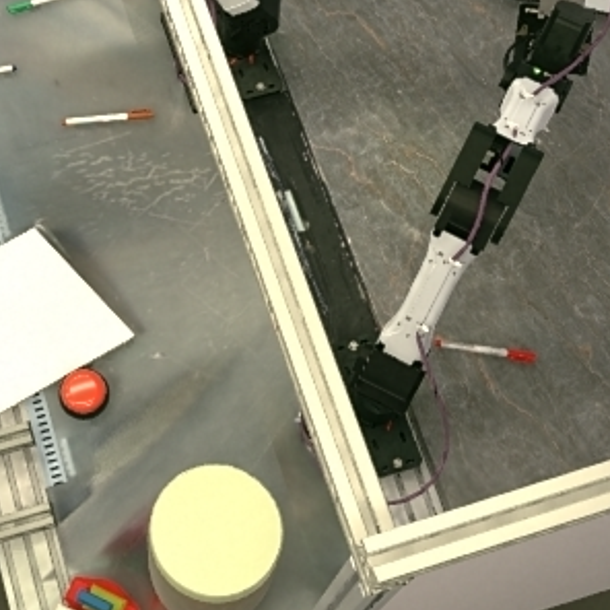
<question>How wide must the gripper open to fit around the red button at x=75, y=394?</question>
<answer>approximately 7 centimetres</answer>
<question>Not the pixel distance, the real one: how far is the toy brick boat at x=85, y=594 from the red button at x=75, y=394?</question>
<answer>approximately 28 centimetres</answer>
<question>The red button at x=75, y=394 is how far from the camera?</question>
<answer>approximately 194 centimetres</answer>
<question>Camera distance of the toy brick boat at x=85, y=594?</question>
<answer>approximately 180 centimetres</answer>
